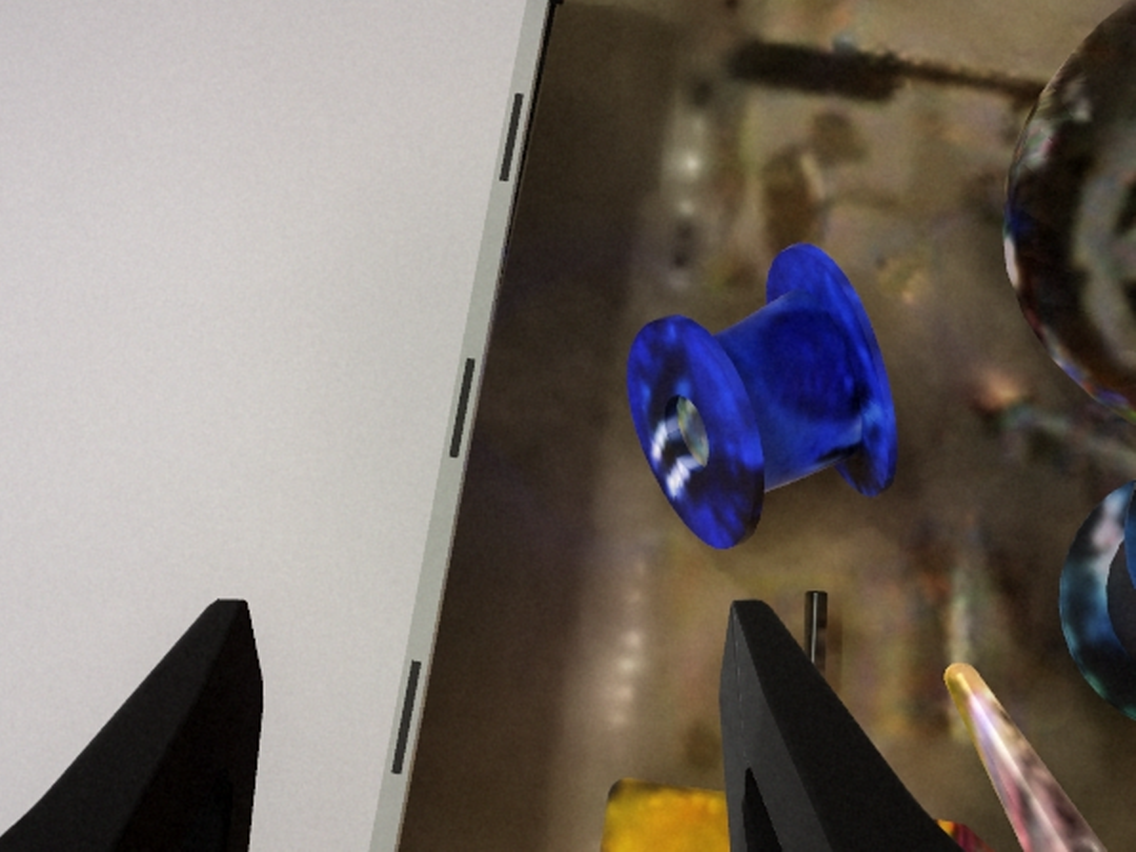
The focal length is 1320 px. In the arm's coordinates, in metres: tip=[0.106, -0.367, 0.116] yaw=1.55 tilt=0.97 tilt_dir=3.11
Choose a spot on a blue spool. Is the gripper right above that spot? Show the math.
Blue spool: pixel (738, 424)
Spot straight below the gripper: (497, 714)
Gap right in the image ~ 0.039 m
Gap up in the image ~ 0.044 m
Image right, in the arm's axes = (cos(yaw), sin(yaw)) = (cos(1.55), sin(1.55)) = (0.021, 1.000)
Image up, in the arm's axes = (-sin(yaw), cos(yaw)) = (-1.000, 0.021)
Move = gap right * image right + gap up * image up = 0.039 * (0.021, 1.000) + 0.044 * (-1.000, 0.021) = (-0.043, 0.040) m
Goal = tip + move = (0.106, -0.367) + (-0.043, 0.040) = (0.063, -0.327) m
Length of the move = sqrt((-0.043)**2 + 0.040**2) = 0.059 m
Lined up (within 0.02 m)? 0.059 >= 0.02, so no
